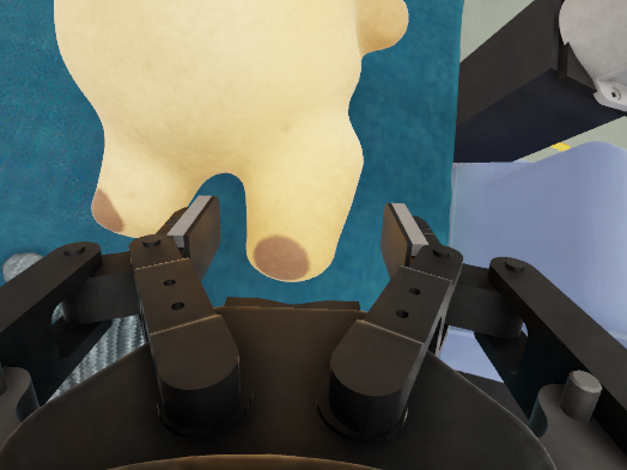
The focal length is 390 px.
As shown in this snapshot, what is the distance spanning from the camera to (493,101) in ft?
1.749

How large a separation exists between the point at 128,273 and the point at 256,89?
0.067 meters

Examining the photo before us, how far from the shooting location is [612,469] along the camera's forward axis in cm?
6.6

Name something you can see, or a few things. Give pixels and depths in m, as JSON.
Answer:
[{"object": "yellow plush toy", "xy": [200, 48], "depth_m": 0.112}]

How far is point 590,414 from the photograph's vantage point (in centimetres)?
7.2

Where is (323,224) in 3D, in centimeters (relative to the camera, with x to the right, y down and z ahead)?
(0.4, -0.5, 14.9)

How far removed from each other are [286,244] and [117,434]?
93 millimetres

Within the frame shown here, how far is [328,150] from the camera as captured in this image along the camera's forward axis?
0.470 feet

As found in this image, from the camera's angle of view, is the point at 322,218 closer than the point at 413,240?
No

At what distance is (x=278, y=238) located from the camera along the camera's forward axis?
0.148 m

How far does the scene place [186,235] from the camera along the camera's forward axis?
0.386 feet

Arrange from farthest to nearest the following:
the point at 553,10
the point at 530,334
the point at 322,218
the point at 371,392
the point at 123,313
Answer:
the point at 553,10 → the point at 322,218 → the point at 123,313 → the point at 530,334 → the point at 371,392

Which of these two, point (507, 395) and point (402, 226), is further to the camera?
point (507, 395)

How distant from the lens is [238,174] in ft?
0.516

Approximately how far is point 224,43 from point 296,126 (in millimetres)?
38

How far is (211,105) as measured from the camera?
0.406ft

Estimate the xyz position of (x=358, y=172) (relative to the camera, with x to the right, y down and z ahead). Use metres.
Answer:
(0.019, -0.026, 0.157)

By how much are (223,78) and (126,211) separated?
0.248 ft
